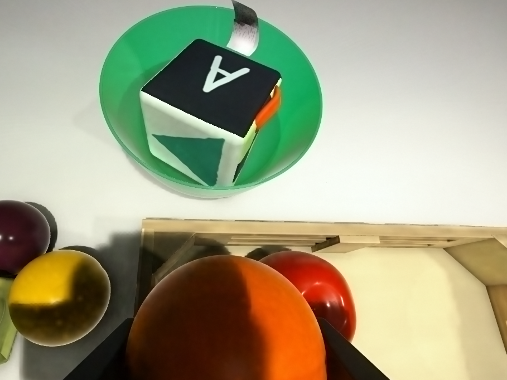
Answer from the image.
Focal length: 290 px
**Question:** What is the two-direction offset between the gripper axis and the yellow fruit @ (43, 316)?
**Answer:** Left: 10.0 centimetres / down: 3.0 centimetres

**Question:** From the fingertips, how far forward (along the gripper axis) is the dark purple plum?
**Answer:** 7.7 centimetres

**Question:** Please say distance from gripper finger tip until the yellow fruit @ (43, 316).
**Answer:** 11.2 centimetres

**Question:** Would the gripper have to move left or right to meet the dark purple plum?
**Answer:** Left

